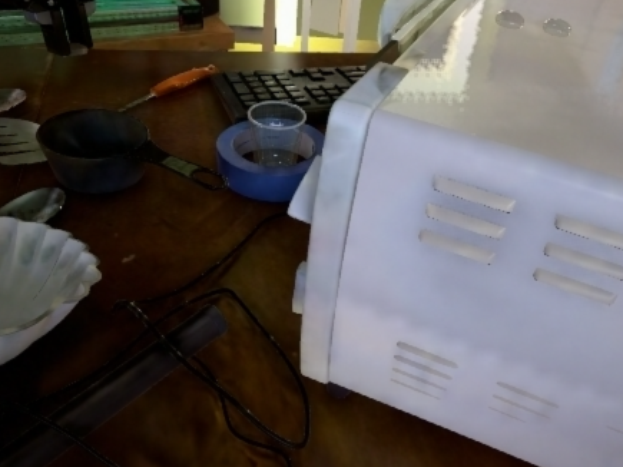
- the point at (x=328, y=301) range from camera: 29 cm
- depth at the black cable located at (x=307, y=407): 32 cm
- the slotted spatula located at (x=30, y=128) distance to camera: 56 cm
